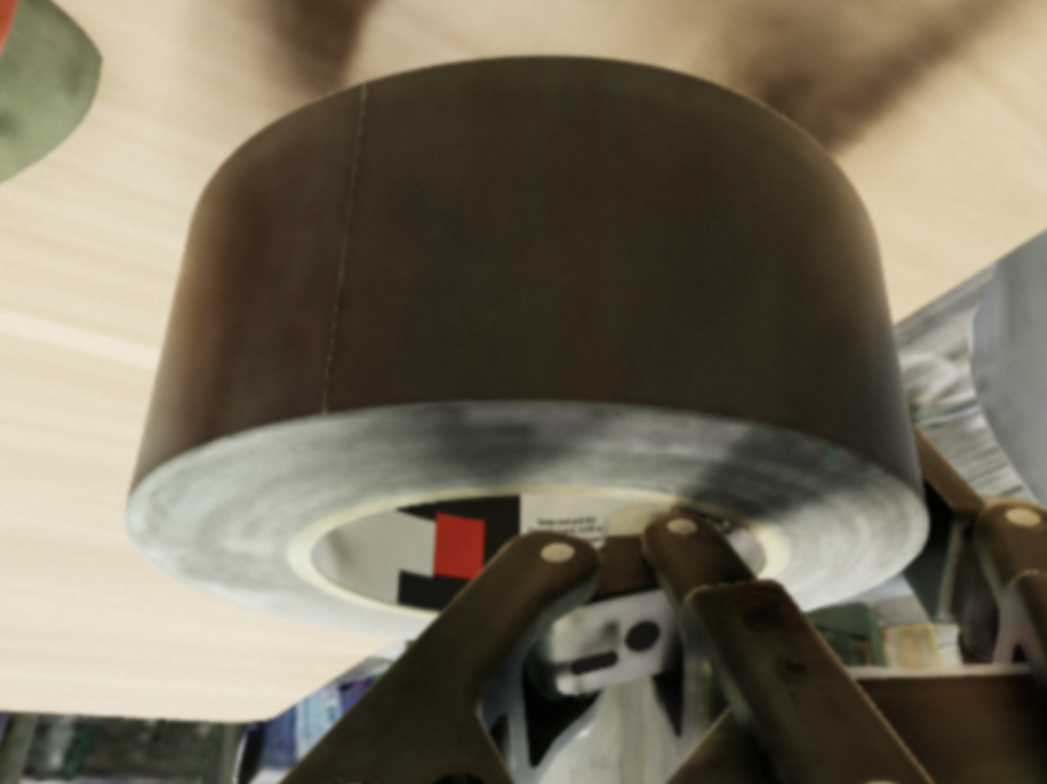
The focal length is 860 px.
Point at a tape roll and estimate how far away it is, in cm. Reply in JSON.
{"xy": [588, 347], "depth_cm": 9.3}
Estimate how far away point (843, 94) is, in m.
0.19
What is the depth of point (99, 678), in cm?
64.6
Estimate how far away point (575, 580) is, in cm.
11.4
